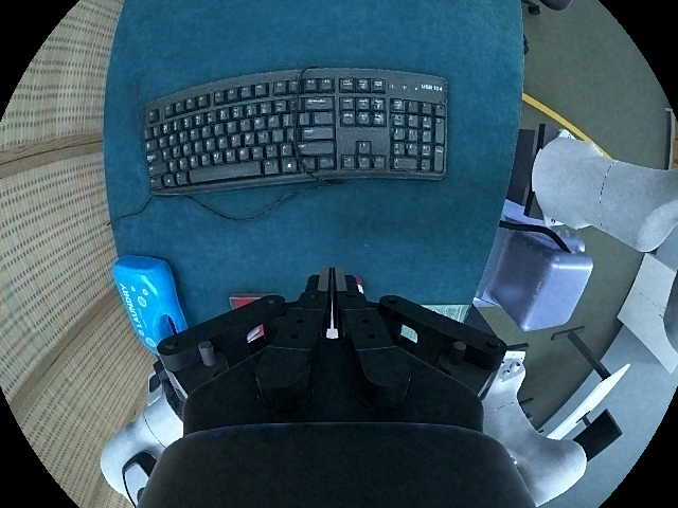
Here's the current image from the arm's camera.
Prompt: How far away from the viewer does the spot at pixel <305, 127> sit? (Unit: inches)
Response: I'd say 11.4 inches.

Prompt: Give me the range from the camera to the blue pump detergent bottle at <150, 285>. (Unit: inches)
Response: About 12.9 inches from the camera.

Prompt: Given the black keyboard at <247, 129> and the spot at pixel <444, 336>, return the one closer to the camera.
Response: The spot at pixel <444, 336>, by the look of it.

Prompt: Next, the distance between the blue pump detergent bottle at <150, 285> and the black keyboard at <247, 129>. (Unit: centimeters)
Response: approx 28.8 centimeters

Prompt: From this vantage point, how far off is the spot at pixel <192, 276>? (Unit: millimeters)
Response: Somewhere near 391 millimeters.

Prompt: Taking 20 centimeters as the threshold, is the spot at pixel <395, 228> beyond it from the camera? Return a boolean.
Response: true

